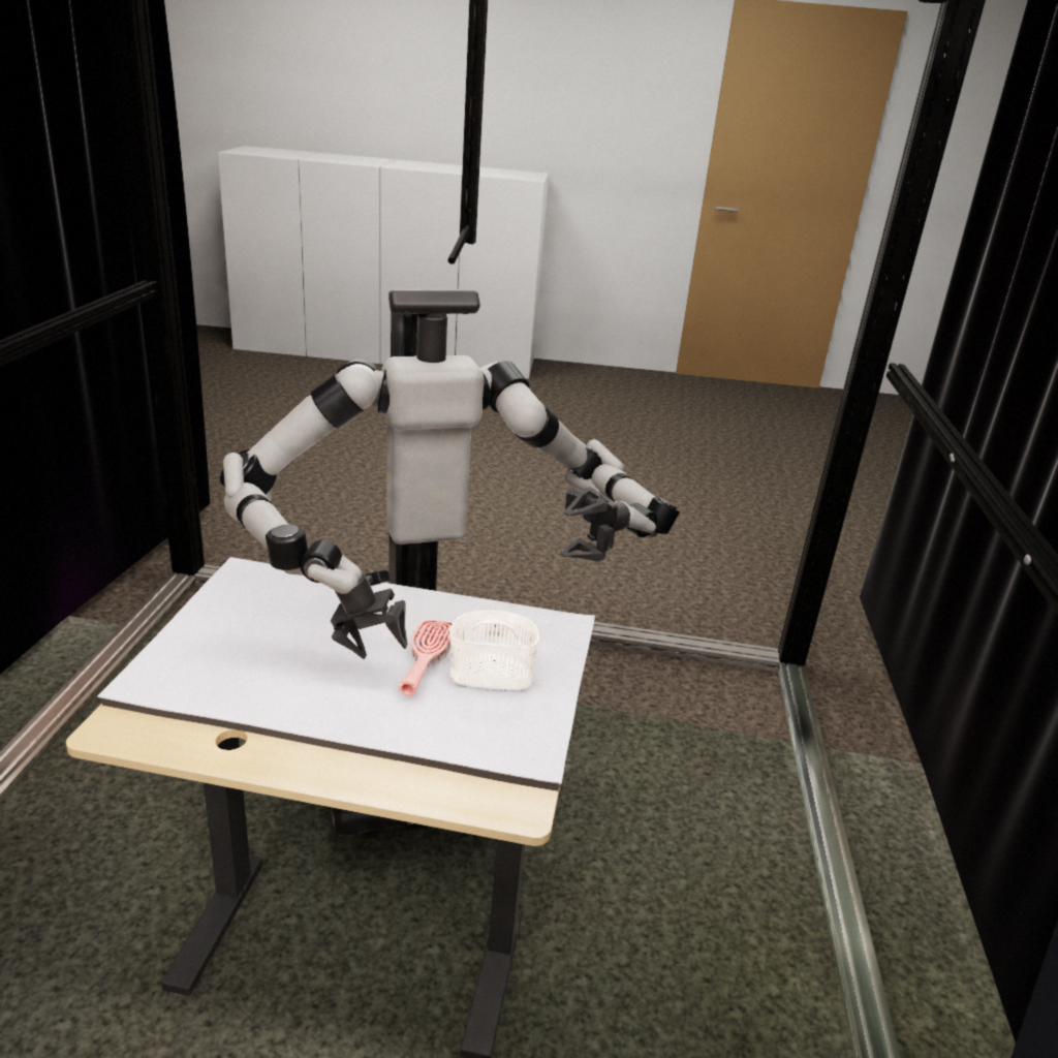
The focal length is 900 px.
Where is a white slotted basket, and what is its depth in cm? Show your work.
Pixel: (467, 679)
Edges: (450, 646), (536, 653)
Span in the image = sqrt((536 - 450)**2 + (653 - 646)**2) = 86 px
Real span ~ 15.3 cm
Distance = focal length * real span / span in the image = 900 * 15.3 / 86 = 160.1 cm
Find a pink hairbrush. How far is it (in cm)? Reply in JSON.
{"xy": [408, 685], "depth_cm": 160.8}
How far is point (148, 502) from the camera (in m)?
3.15
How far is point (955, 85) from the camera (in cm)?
212.6
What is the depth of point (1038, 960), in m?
1.73
